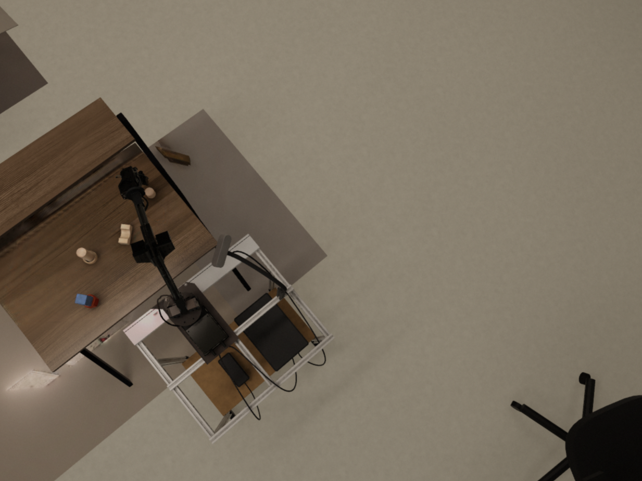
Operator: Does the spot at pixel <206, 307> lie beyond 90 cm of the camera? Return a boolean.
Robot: True
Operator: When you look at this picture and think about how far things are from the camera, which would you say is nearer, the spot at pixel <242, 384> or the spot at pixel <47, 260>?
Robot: The spot at pixel <47, 260>.
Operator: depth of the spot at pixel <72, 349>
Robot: 164 cm.
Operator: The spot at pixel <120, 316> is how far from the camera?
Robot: 167 cm.
